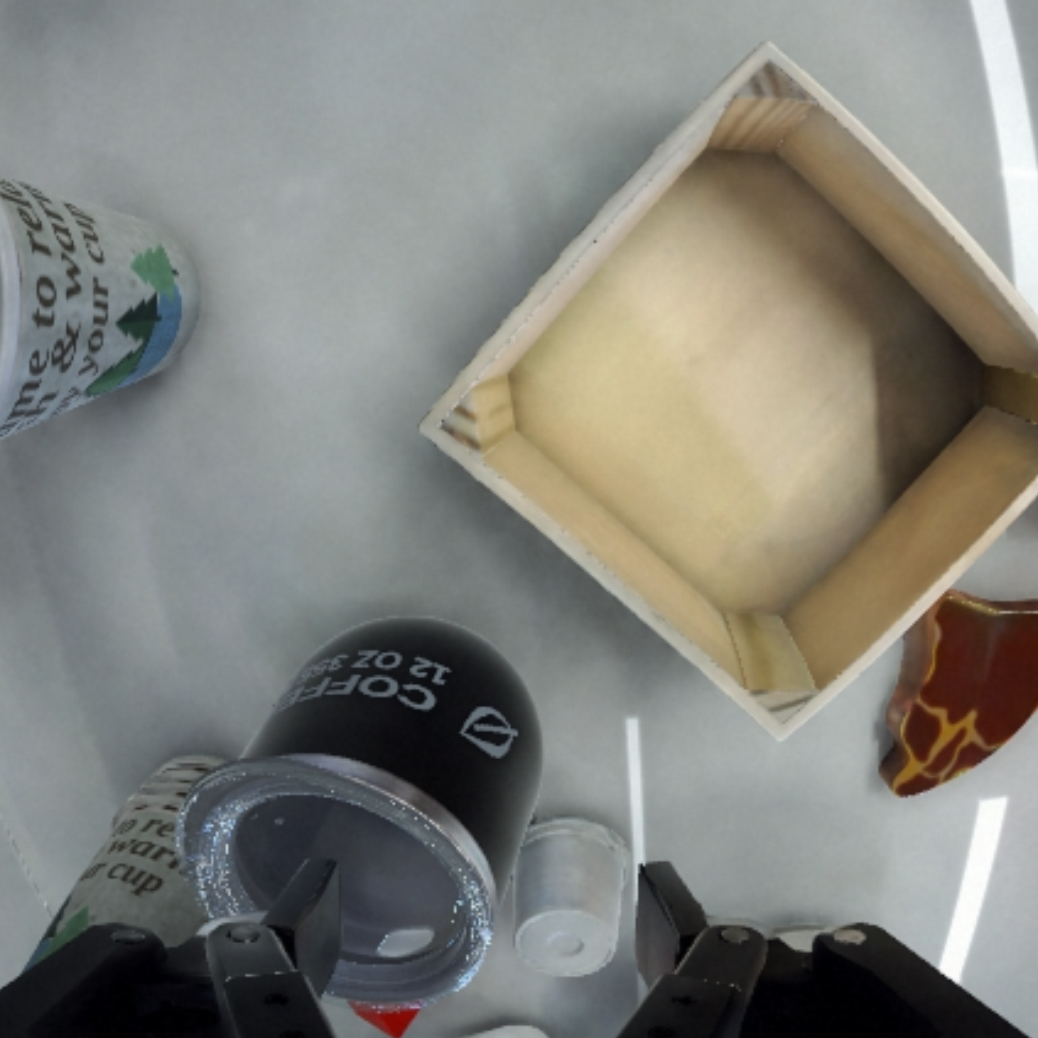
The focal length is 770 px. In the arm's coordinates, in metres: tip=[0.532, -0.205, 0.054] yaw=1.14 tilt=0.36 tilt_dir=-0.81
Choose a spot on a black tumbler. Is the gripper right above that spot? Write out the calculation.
Black tumbler: pixel (445, 730)
Where the gripper would land: (526, 747)
Offset right in the image ≈ -0.018 m
Offset up in the image ≈ 0.019 m
Image right, in the arm's axes = (cos(yaw), sin(yaw)) = (cos(1.14), sin(1.14)) = (0.418, 0.909)
Image up, in the arm's axes = (-sin(yaw), cos(yaw)) = (-0.909, 0.418)
Move = offset right * image right + offset up * image up = -0.018 * (0.418, 0.909) + 0.019 * (-0.909, 0.418) = (-0.025, -0.008) m
Goal = tip + move = (0.532, -0.205) + (-0.025, -0.008) = (0.507, -0.213) m
Length of the move = sqrt((-0.025)^2 + (-0.008)^2) = 0.026 m
Lined up (within 0.02 m)? 0.026 >= 0.02, so no
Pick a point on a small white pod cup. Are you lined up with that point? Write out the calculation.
Small white pod cup: pixel (565, 867)
Where the gripper would land: (526, 747)
Offset right in the image ≈ 0.012 m
Offset up in the image ≈ -0.070 m
Image right, in the arm's axes = (cos(yaw), sin(yaw)) = (cos(1.14), sin(1.14)) = (0.418, 0.909)
Image up, in the arm's axes = (-sin(yaw), cos(yaw)) = (-0.909, 0.418)
Move = offset right * image right + offset up * image up = 0.012 * (0.418, 0.909) + (-0.070) * (-0.909, 0.418) = (0.069, -0.018) m
Goal = tip + move = (0.532, -0.205) + (0.069, -0.018) = (0.601, -0.223) m
Length of the move = sqrt(0.069^2 + (-0.018)^2) = 0.071 m
Lined up (within 0.02 m)? 0.071 >= 0.02, so no
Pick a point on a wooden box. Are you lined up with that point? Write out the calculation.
Wooden box: pixel (818, 364)
Where the gripper would land: (526, 747)
Offset right in the image ≈ 0.086 m
Offset up in the image ≈ 0.110 m
Image right, in the arm's axes = (cos(yaw), sin(yaw)) = (cos(1.14), sin(1.14)) = (0.418, 0.909)
Image up, in the arm's axes = (-sin(yaw), cos(yaw)) = (-0.909, 0.418)
Move = offset right * image right + offset up * image up = 0.086 * (0.418, 0.909) + 0.110 * (-0.909, 0.418) = (-0.064, 0.124) m
Goal = tip + move = (0.532, -0.205) + (-0.064, 0.124) = (0.468, -0.081) m
Length of the move = sqrt((-0.064)^2 + 0.124^2) = 0.140 m
Lined up (within 0.02 m)? 0.140 >= 0.02, so no
